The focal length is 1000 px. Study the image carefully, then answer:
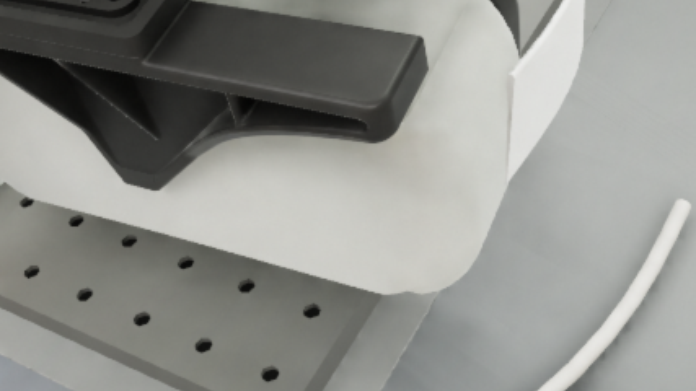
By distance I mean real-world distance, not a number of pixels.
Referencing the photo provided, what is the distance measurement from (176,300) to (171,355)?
22 mm

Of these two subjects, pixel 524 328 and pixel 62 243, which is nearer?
pixel 524 328

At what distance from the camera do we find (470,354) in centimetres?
31.1

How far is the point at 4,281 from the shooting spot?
0.344m

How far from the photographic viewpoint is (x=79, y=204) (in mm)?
309

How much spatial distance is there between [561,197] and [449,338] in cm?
6.8

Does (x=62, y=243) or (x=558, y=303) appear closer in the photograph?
(x=558, y=303)

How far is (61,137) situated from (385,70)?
137mm

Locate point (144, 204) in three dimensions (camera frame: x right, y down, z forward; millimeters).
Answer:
(-60, 3, 292)

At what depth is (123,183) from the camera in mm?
289

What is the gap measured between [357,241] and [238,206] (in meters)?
0.036

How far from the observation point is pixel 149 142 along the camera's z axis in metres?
0.253

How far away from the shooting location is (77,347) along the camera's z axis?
1.093ft

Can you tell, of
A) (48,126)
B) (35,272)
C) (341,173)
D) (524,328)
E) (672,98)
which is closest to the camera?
(341,173)

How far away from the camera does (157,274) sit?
1.099 ft

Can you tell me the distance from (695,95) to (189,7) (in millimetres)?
232

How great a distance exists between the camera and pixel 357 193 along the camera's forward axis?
243 millimetres

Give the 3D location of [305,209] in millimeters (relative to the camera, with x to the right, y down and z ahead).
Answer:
(-11, 4, 258)

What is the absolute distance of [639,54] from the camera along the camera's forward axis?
1.280 feet

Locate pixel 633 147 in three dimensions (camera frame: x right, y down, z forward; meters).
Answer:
(0.100, -0.017, 0.358)

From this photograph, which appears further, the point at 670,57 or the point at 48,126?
the point at 670,57

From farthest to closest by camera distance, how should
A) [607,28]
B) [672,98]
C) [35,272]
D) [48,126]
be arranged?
[607,28] → [672,98] → [35,272] → [48,126]
